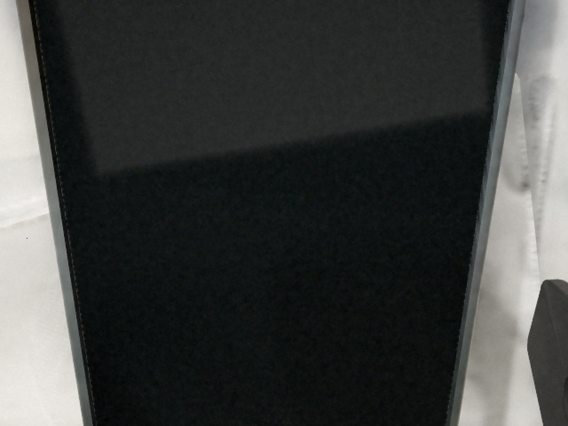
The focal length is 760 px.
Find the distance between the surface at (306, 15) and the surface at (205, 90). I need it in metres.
About 0.020 m

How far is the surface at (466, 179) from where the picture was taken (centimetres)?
About 13.1 cm

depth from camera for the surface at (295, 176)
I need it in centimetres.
About 12.9 cm

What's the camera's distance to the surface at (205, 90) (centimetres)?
About 12.1 cm

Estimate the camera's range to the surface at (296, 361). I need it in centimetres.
About 14.9 cm

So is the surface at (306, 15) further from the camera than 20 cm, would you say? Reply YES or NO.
NO

